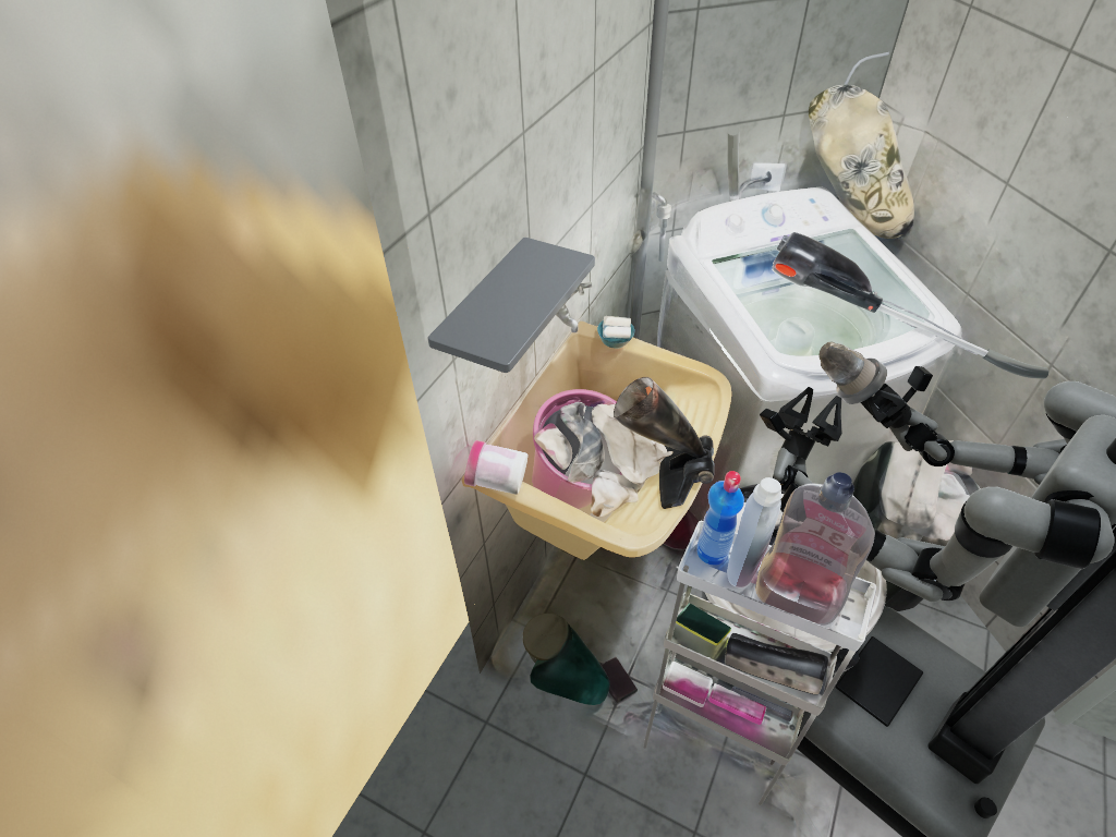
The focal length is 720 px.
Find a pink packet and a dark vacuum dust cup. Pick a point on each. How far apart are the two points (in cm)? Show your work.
Pink packet: pixel (723, 695), depth: about 173.5 cm
Dark vacuum dust cup: pixel (687, 458), depth: about 158.9 cm
Difference across the image: about 59.4 cm
Depth difference = 173.5 - 158.9 = 14.6 cm
Distance = sqrt(difference across the image^2 + depth difference^2) = sqrt(59.4^2 + 14.6^2) = 61.2 cm
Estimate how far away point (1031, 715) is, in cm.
151.1
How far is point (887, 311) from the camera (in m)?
1.775
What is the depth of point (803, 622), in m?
1.288
